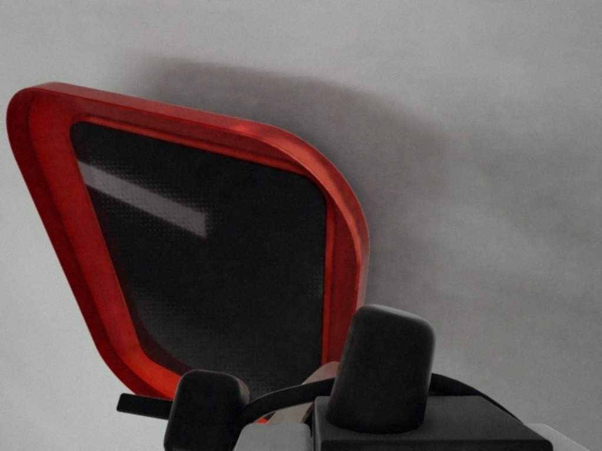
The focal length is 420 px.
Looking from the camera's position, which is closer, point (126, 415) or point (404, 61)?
point (404, 61)

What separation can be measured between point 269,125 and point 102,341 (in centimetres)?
11.1

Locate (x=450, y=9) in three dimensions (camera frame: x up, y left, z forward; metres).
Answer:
(0.039, -0.027, 0.076)

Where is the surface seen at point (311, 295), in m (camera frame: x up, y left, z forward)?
(-0.015, -0.002, 0.090)

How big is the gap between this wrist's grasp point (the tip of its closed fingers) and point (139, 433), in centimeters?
23.9

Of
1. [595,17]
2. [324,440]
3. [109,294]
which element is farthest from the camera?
[109,294]

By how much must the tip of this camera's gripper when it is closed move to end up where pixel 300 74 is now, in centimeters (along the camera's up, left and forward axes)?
(6.3, -0.1, 0.2)

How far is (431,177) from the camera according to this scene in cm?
9.4

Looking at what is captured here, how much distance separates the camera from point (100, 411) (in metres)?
0.29

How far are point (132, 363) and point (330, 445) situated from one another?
5.74 inches

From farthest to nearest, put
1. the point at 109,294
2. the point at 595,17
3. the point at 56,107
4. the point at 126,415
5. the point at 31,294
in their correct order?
the point at 126,415 > the point at 31,294 > the point at 109,294 > the point at 56,107 > the point at 595,17

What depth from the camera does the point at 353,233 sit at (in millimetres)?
64

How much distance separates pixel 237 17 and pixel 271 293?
0.208ft

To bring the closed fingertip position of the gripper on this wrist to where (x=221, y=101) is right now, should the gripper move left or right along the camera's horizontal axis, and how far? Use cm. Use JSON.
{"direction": "left", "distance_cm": 1.9}

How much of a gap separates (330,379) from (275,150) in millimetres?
49

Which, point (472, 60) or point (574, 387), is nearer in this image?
point (472, 60)

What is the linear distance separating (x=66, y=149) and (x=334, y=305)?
2.99 inches

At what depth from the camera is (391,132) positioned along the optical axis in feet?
0.30

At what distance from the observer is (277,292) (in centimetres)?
9.5

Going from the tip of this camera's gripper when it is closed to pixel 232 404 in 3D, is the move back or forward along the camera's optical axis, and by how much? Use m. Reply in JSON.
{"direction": "back", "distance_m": 0.064}

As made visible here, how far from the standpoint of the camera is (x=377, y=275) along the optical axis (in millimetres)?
116

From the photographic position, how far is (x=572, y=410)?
10.8 centimetres

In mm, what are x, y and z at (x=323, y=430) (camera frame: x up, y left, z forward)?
(-11, -1, 23)

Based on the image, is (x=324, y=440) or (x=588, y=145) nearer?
(x=324, y=440)

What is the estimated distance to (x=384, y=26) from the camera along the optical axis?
83 mm

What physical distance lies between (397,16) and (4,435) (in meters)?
0.66

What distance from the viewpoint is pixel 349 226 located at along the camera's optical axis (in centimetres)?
6.3
